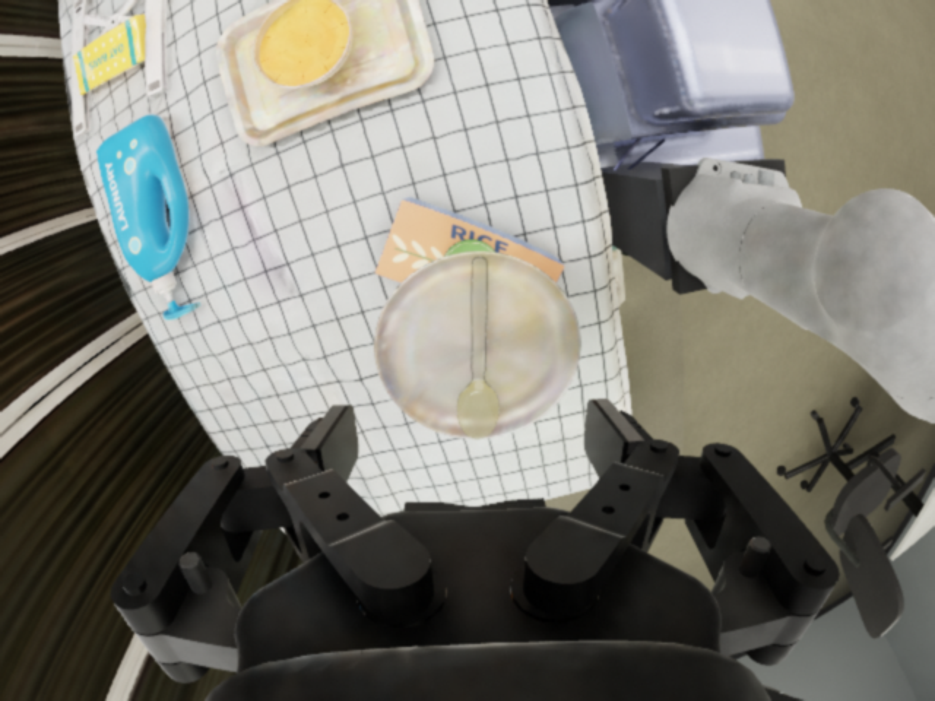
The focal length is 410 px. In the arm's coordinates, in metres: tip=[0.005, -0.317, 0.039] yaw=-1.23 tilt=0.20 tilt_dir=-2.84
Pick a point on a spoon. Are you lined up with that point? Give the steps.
Spoon: at (472, 402)
Going straight down, the gripper lands at: (468, 306)
Offset right in the picture ≈ 0.002 m
Offset up in the picture ≈ -0.072 m
Picture right, in the arm's axes = (cos(yaw), sin(yaw)) = (cos(-1.23), sin(-1.23)) = (0.334, -0.942)
Picture up, in the arm's axes = (-sin(yaw), cos(yaw)) = (0.942, 0.334)
Move = offset right · picture right + offset up · picture up = 0.002 · (0.334, -0.942) + (-0.072) · (0.942, 0.334) = (-0.067, -0.026) m
Goal = tip + move = (0.005, -0.317) + (-0.067, -0.026) = (-0.062, -0.343) m
Length of the move = √((-0.067)² + (-0.026)²) = 0.072 m
Lined up (within 0.02 m)? 0.072 ≥ 0.02, so no
